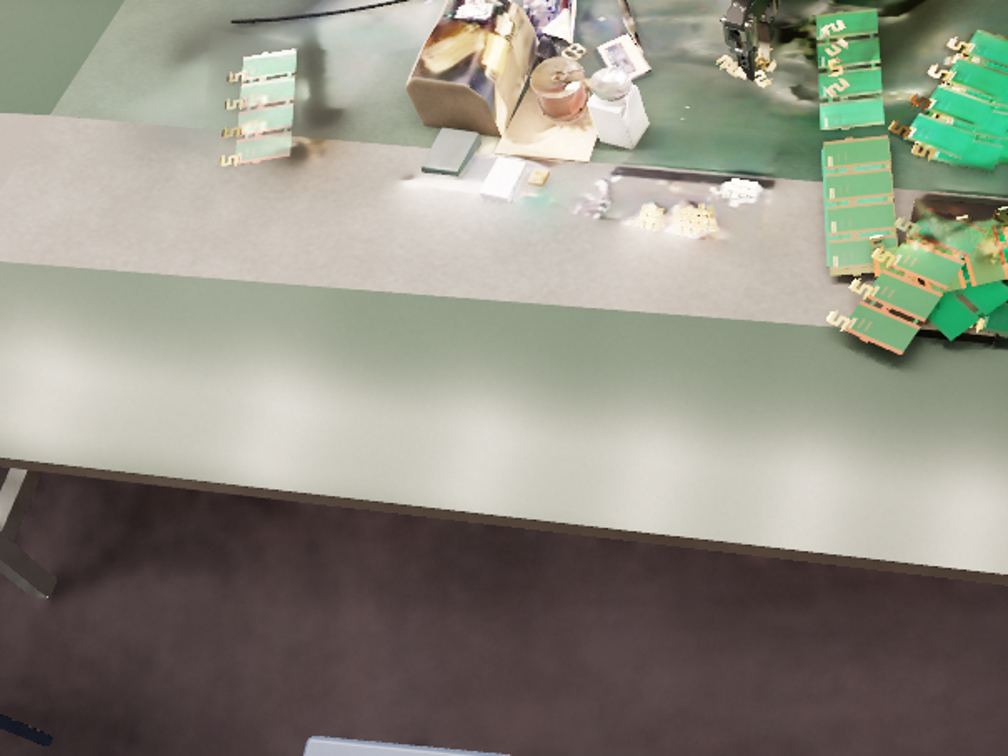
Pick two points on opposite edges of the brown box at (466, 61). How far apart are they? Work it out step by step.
Actual size ≈ 14.7 cm
Endpoints: (424, 43), (524, 85)
Size in the image = sqrt((524 - 424)^2 + (85 - 43)^2) = 108 px
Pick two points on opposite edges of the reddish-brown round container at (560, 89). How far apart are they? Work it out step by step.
Actual size ≈ 8.8 cm
Endpoints: (549, 58), (571, 119)
Size in the image = sqrt((571 - 549)^2 + (119 - 58)^2) = 65 px
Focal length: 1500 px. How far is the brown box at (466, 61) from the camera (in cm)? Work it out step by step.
Depth = focal length * actual size / size in the image = 1500 * 14.7 / 108 = 204.2 cm
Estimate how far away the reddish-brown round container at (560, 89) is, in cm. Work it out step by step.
Depth = focal length * actual size / size in the image = 1500 * 8.8 / 65 = 203.1 cm
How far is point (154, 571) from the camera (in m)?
2.68
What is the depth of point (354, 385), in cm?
186.0
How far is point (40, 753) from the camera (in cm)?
255.9
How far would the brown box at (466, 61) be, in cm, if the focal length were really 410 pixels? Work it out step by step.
Depth = focal length * actual size / size in the image = 410 * 14.7 / 108 = 55.8 cm
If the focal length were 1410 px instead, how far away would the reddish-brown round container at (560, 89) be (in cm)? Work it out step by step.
Depth = focal length * actual size / size in the image = 1410 * 8.8 / 65 = 190.9 cm
